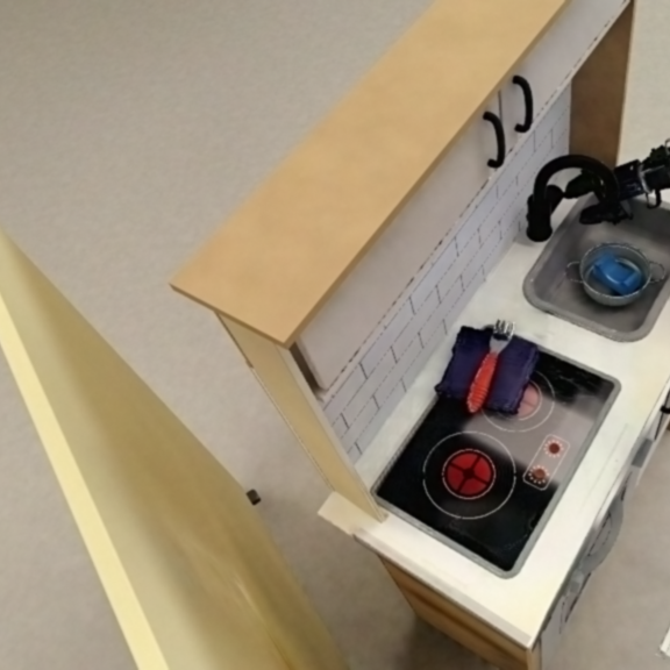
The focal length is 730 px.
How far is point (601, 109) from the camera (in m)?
1.000
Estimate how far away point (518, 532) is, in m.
0.812
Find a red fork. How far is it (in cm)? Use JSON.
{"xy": [478, 382], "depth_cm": 88.9}
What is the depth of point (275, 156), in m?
2.209
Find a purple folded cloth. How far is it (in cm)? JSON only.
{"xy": [510, 378], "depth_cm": 90.0}
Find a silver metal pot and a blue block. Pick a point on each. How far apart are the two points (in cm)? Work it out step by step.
Silver metal pot: at (631, 261), depth: about 107.2 cm
Blue block: at (612, 272), depth: about 104.6 cm
Gap across the image: about 3.9 cm
Depth gap = 107.2 - 104.6 = 2.6 cm
Straight-line distance = sqrt(gap across the image^2 + depth gap^2) = sqrt(3.9^2 + 2.6^2) = 4.7 cm
